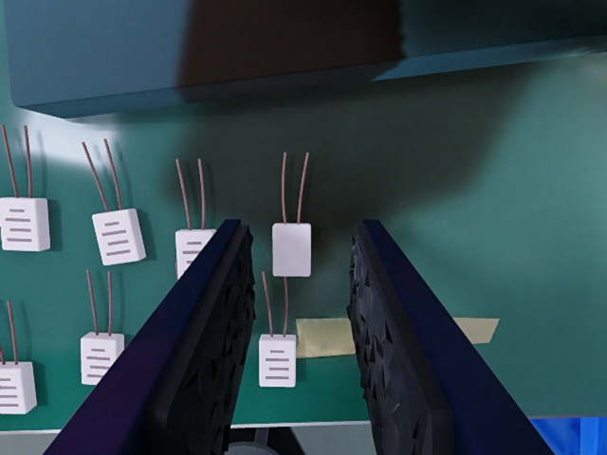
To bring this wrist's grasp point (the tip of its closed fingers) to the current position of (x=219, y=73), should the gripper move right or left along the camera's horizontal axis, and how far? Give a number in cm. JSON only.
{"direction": "left", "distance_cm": 1.9}

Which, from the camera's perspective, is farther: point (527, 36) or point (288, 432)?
point (288, 432)

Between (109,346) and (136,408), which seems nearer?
(136,408)

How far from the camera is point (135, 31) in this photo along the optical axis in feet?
0.249

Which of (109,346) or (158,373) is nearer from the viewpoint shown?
(158,373)

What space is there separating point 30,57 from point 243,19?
49 mm

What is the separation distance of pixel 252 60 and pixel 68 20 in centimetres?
4.2

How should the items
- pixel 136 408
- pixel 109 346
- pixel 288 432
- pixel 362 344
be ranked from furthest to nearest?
pixel 288 432, pixel 109 346, pixel 362 344, pixel 136 408

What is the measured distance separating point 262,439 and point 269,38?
23.28 inches

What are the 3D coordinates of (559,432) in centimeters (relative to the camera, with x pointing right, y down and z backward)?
(36.3, 29.2, -48.1)

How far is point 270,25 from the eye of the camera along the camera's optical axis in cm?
7.6

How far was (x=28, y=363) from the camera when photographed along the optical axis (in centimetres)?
10.2

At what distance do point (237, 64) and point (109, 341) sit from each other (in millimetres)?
84

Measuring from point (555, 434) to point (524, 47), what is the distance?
615 millimetres

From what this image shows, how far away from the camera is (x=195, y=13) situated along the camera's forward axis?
0.247ft

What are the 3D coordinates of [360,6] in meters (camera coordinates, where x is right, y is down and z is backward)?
(0.013, -0.049, -0.075)

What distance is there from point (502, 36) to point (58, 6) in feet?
0.325

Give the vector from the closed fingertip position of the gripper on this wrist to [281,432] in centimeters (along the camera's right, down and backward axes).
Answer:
(-3.8, 34.6, -50.6)

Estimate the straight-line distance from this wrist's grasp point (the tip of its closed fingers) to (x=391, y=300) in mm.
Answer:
36

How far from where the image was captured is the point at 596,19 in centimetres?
7.5

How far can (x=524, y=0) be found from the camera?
7.5 centimetres

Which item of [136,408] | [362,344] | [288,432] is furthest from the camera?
[288,432]

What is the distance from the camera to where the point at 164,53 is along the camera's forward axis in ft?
0.251

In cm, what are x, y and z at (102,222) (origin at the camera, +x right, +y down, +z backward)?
(-5.5, -0.1, -9.3)

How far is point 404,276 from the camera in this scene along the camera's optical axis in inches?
2.09

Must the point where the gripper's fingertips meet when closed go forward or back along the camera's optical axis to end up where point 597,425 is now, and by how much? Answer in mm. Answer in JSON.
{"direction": "forward", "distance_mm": 343}

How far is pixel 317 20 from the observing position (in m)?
0.075
